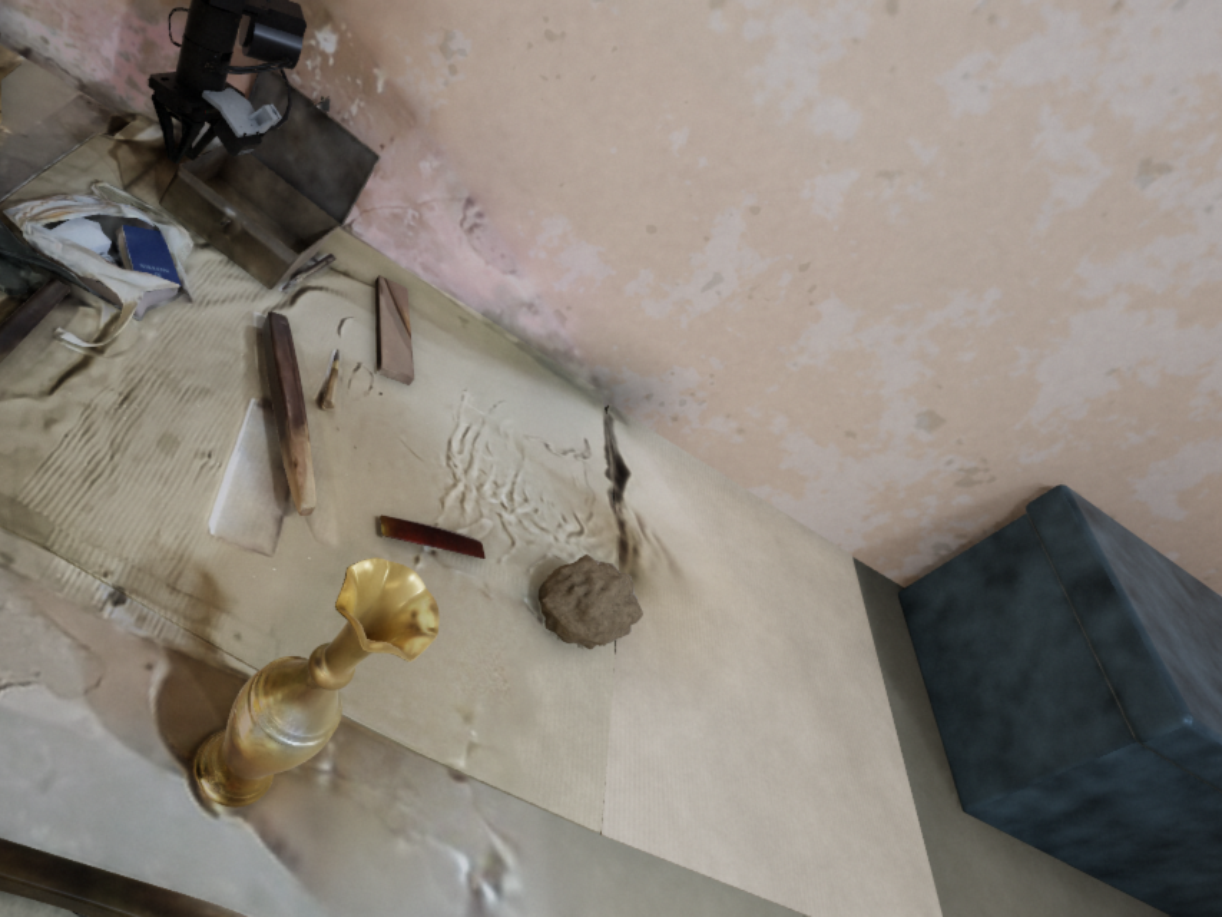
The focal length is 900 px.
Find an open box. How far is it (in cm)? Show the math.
Position in the image: (284, 197)
Endpoints: (209, 242), (344, 126)
Apparent size = √((344 - 209)² + (242 - 126)²) = 178 px
True size ≈ 24.0 cm
Distance from the camera = focal length · true size / apparent size = 900 · 24.0 / 178 = 121.3 cm
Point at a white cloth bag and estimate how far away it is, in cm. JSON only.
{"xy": [156, 294], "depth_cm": 105.9}
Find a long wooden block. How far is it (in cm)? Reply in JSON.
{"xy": [281, 350], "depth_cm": 109.2}
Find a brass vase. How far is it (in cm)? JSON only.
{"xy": [307, 707], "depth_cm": 67.7}
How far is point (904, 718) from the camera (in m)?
1.483
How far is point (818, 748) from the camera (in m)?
1.295
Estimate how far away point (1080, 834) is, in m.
1.419
